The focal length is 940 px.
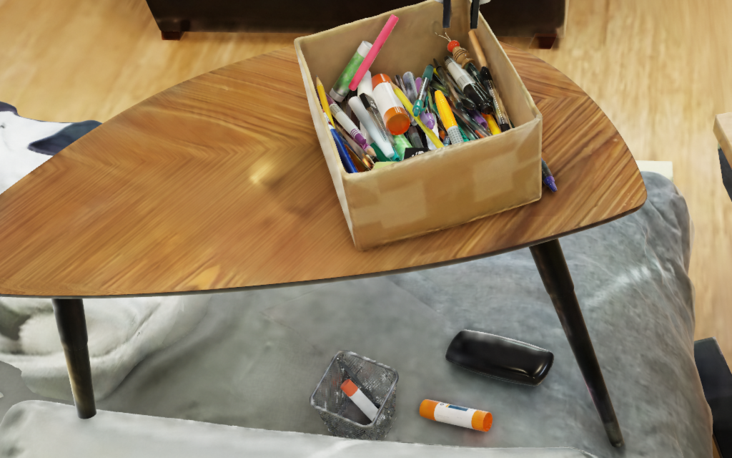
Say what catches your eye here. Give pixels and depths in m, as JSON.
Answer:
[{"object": "writing instrument", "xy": [422, 96], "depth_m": 0.988}, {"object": "wire mesh pen cup", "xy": [349, 413], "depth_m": 1.348}, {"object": "black case", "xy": [483, 346], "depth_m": 1.364}, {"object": "pale marker", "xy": [354, 104], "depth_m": 1.023}]

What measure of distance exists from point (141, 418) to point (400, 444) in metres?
0.350

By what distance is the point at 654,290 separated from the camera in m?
1.502

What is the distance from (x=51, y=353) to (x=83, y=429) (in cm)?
26.5

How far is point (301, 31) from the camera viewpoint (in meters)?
2.674

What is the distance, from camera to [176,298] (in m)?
1.485

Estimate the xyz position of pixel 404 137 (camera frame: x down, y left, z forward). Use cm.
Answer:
(-9.8, -4.2, 100.6)

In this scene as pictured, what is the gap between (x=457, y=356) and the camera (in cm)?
137.2

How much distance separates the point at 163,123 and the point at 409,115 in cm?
31.2

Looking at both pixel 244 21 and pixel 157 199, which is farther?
pixel 244 21

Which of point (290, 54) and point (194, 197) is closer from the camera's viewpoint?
point (194, 197)

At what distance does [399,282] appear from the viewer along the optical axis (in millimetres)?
1505

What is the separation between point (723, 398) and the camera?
1654 millimetres

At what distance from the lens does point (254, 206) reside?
1010 millimetres

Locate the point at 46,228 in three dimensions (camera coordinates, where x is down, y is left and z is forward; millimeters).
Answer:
(0, 351, 1029)

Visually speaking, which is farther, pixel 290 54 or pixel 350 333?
pixel 350 333

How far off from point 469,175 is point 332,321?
62.5 cm

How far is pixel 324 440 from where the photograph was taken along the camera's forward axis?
1.183 m
